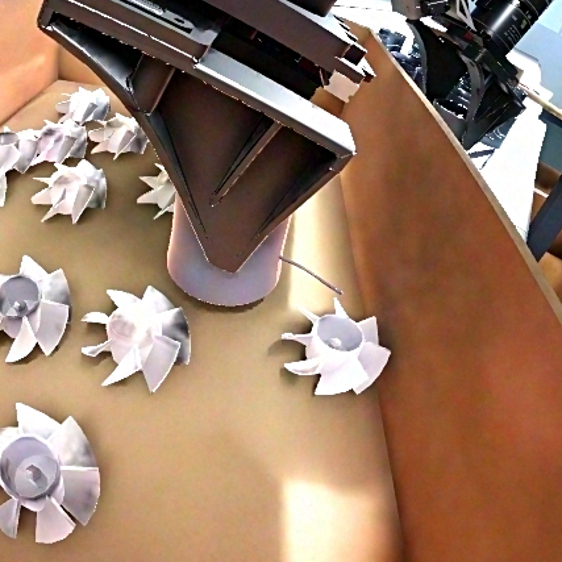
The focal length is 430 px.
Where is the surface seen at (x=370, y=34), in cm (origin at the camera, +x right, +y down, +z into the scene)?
(6.9, -20.1, 30.6)

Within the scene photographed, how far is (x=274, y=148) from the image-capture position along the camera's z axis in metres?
0.135

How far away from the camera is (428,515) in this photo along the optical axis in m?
0.123

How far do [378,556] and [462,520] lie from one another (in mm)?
47

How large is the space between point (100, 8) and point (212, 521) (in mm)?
159

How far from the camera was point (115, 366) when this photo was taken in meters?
0.169

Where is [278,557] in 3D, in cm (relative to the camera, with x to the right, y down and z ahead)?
(-0.4, 9.5, 12.9)

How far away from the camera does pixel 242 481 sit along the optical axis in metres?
0.147

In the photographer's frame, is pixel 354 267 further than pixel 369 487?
Yes

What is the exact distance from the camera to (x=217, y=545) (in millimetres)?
128

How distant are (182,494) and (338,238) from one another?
0.583 feet

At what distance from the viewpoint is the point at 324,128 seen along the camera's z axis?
11.7 cm

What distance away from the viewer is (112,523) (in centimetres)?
12.5

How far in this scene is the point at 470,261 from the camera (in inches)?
4.75

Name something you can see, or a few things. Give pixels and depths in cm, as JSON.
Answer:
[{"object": "white impeller", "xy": [11, 150], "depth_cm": 22.5}]

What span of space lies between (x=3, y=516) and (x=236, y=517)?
0.081 m

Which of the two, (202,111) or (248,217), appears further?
(248,217)

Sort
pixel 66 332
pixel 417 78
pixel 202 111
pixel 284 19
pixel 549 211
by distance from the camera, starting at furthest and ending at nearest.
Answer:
1. pixel 549 211
2. pixel 417 78
3. pixel 66 332
4. pixel 202 111
5. pixel 284 19
